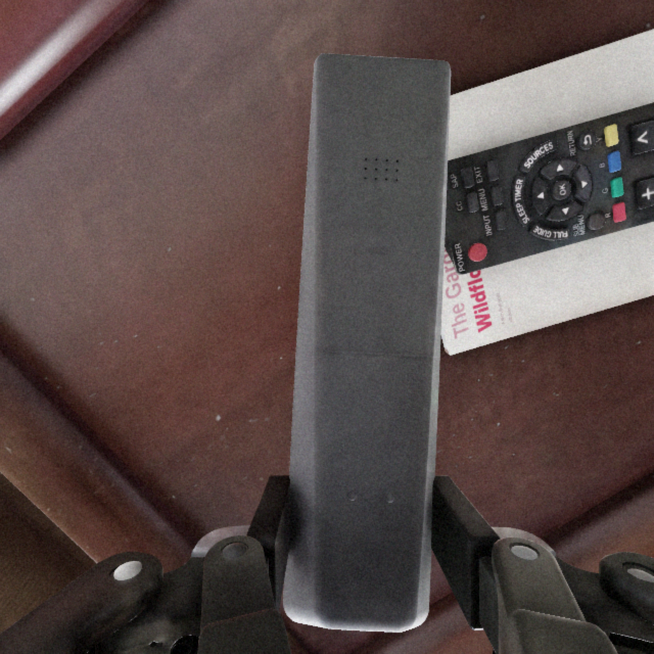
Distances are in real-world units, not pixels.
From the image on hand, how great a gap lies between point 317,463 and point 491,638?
5.1 cm

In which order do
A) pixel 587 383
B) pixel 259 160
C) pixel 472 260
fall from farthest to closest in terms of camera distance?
pixel 587 383 → pixel 259 160 → pixel 472 260

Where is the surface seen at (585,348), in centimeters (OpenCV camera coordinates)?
(14.6, 1.2, 20.2)

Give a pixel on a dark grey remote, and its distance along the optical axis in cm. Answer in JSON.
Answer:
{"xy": [376, 396], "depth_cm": 9.9}

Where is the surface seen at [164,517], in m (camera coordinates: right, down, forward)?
(-0.097, 0.114, 0.213)

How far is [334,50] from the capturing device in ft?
0.563

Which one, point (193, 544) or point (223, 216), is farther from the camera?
point (193, 544)

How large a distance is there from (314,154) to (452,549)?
0.392ft

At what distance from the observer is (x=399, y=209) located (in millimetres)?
106

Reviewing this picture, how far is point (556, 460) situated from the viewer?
21.6 cm

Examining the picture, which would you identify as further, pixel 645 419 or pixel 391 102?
pixel 645 419

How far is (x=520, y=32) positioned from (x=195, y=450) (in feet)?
0.908

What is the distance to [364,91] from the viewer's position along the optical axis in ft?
0.369

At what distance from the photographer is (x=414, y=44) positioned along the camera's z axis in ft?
0.562

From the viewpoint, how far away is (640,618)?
6.3 cm

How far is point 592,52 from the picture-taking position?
0.164 m

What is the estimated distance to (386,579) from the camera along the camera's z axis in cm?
9.2

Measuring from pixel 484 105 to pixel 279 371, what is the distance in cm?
16.8
